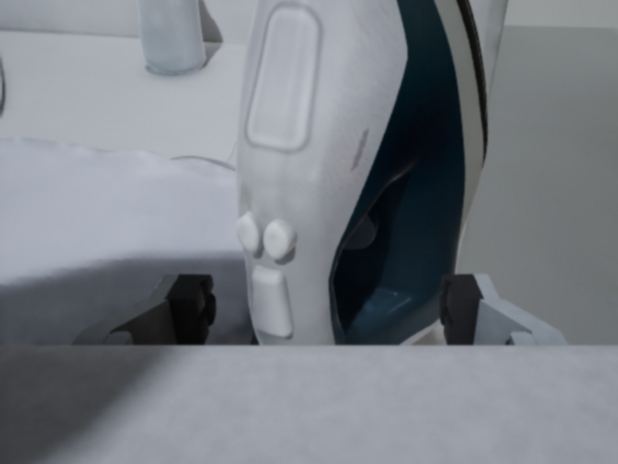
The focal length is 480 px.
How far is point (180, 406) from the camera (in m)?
0.10
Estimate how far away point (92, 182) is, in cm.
33.2
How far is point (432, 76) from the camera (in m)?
0.16
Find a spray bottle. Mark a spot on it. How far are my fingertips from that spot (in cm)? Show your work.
Where the fingertips would meet: pixel (327, 289), depth ≈ 16.5 cm
Spray bottle: pixel (166, 18), depth ≈ 53.3 cm
Ahead = object depth − fingertip depth = 53.3 − 16.5 = 36.8 cm
Right of the fingertips ≈ -19.6 cm
Down from the fingertips ≈ -25.1 cm
Straight-line distance = √(ahead² + right² + down²) = √(36.8² + (-19.6)² + (-25.1)²) = 48.7 cm
